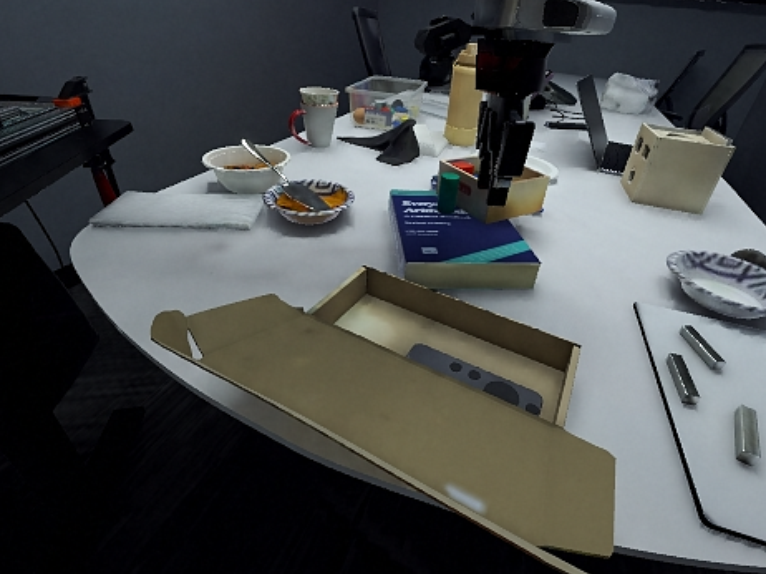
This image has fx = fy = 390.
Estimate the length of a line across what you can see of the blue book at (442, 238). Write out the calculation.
True span ≈ 19.1 cm
Endpoints: (392, 238), (521, 238)
Span in the image = 521 − 392 = 129 px
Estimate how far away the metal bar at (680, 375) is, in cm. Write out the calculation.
True span ≈ 5.8 cm
Endpoints: (670, 353), (693, 404)
Span in the image = √((693 − 670)² + (404 − 353)²) = 56 px
Distance = focal length × true span / span in the image = 390 × 5.8 / 56 = 40.4 cm
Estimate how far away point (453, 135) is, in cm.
110.0
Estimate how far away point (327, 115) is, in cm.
93.8
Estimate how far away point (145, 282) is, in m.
0.481
